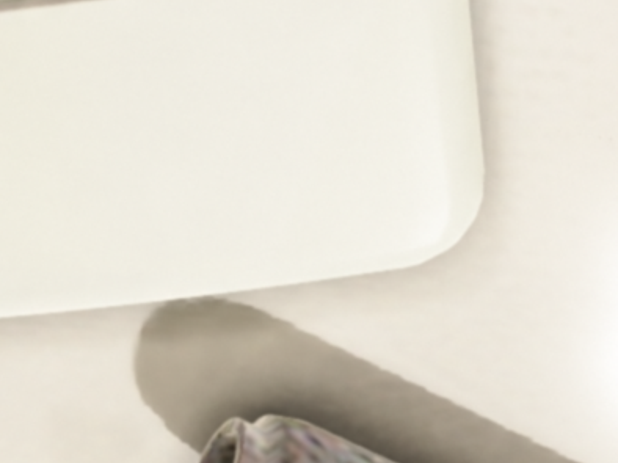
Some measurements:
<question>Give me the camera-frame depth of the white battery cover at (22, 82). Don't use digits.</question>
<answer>Eleven centimetres.</answer>
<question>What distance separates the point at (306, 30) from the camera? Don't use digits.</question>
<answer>Eleven centimetres.</answer>
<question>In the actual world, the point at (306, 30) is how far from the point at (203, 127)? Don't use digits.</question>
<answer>One centimetre.</answer>
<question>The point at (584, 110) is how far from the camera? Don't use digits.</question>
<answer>Twelve centimetres.</answer>
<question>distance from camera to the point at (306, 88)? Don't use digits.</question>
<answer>Eleven centimetres.</answer>
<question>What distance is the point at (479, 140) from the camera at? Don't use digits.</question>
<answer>Twelve centimetres.</answer>
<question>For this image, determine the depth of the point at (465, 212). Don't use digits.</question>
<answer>Twelve centimetres.</answer>
